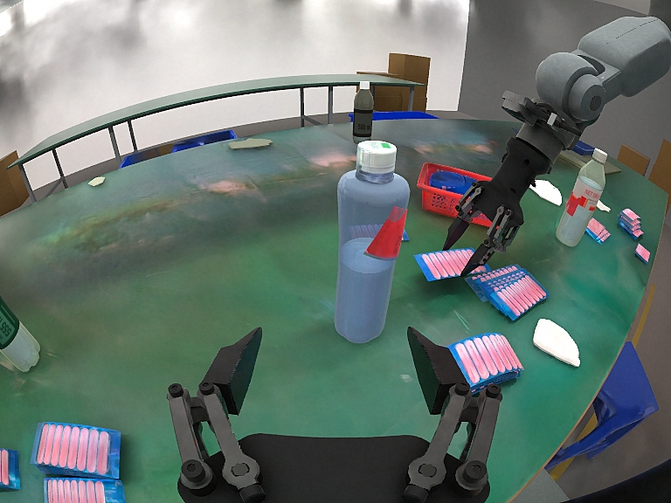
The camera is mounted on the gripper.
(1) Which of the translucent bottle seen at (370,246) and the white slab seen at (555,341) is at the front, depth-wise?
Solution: the translucent bottle
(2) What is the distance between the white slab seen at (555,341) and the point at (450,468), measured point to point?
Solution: 38.1 centimetres
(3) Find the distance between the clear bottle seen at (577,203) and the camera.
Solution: 45.5 centimetres
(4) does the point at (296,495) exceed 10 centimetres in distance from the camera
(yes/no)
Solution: no
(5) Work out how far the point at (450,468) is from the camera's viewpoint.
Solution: 6.7 centimetres
